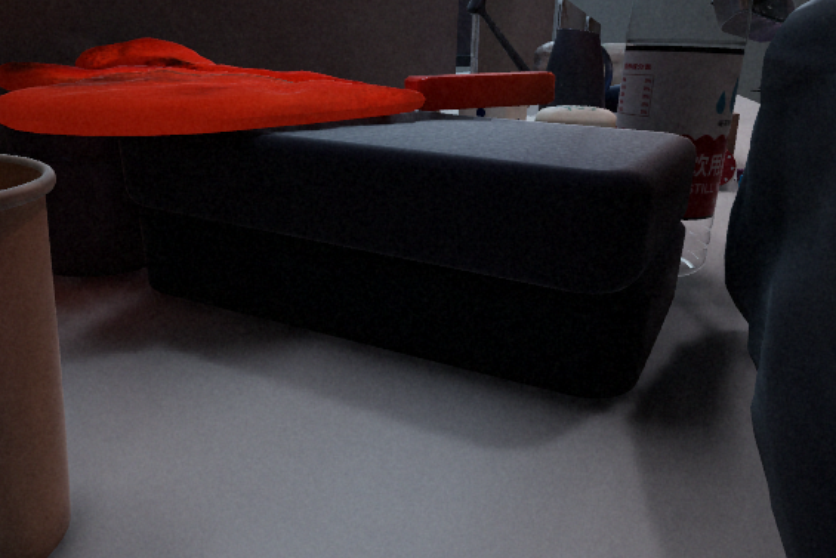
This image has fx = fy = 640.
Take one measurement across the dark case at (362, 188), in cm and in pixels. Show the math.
Physical size ≈ 25.5 cm
Opposite edges: (123, 167), (681, 218)
Size in pixels = sqrt((681 - 123)^2 + (218 - 167)^2) = 560 px
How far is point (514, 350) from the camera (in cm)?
24.9
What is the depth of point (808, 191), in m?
0.18
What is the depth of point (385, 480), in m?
0.20
